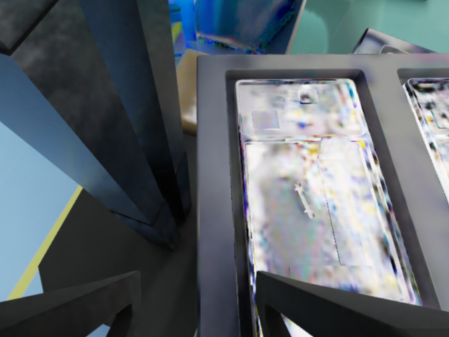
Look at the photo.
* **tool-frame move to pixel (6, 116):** Left 12.5 cm, up 7.9 cm, forward 6.8 cm.
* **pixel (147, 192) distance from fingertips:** 22.1 cm.
